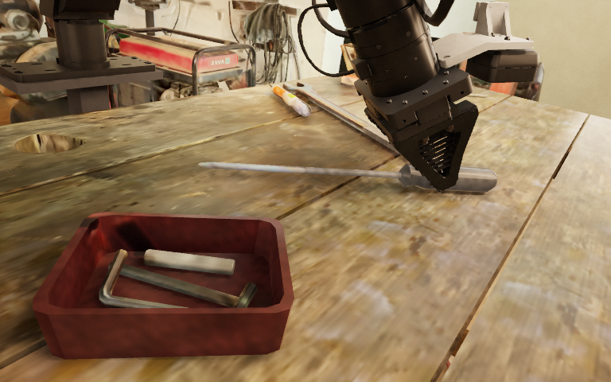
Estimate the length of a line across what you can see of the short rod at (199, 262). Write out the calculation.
Physical size ≈ 5.1 cm
Edge pixels: (144, 256), (234, 267)
Apparent size = √((234 - 144)² + (267 - 256)²) = 91 px
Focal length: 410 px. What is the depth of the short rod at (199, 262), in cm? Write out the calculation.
Depth = focal length · physical size / apparent size = 410 · 5.1 / 91 = 23.0 cm
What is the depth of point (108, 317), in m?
0.168
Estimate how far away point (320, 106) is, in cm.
58.6
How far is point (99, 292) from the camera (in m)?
0.203
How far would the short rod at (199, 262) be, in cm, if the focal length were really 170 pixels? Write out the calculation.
Depth = focal length · physical size / apparent size = 170 · 5.1 / 91 = 9.5 cm
